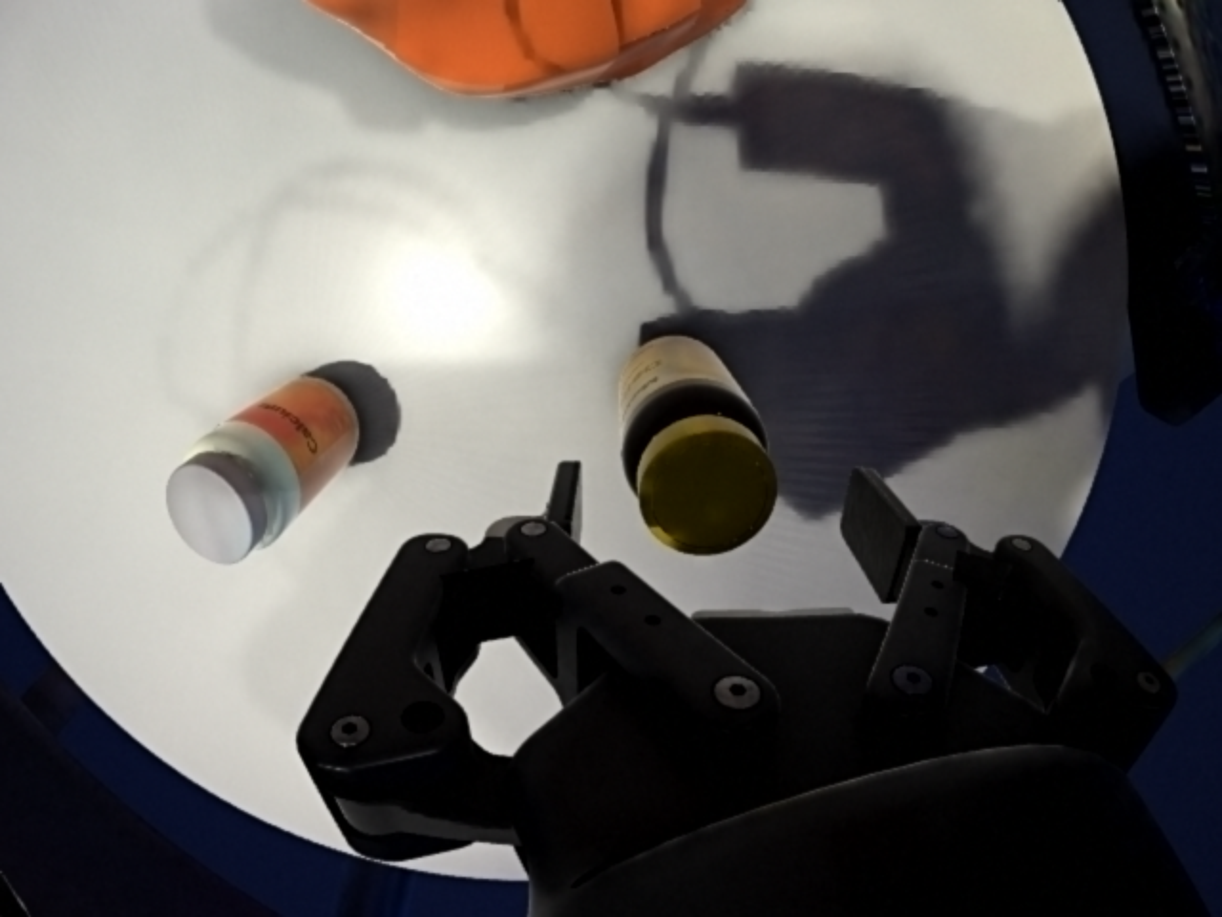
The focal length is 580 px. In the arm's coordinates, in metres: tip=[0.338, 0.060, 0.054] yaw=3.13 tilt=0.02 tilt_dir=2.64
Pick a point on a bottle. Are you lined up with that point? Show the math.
Bottle: pixel (287, 426)
Going straight down, the gripper lands at: (679, 387)
Offset right in the picture ≈ -0.159 m
Offset up in the picture ≈ -0.001 m
Picture right, in the arm's axes = (cos(yaw), sin(yaw)) = (cos(3.13), sin(3.13)) = (-1.000, 0.012)
Picture up, in the arm's axes = (-sin(yaw), cos(yaw)) = (-0.012, -1.000)
Move = offset right × picture right + offset up × picture up = -0.159 × (-1.000, 0.012) + (-0.001) × (-0.012, -1.000) = (0.159, -0.001) m
New position = tip + move = (0.338, 0.060) + (0.159, -0.001) = (0.497, 0.059) m
Distance to move = √(0.159² + (-0.001)²) = 0.159 m
Lined up (within 0.02 m)? 0.159 ≥ 0.02, so no
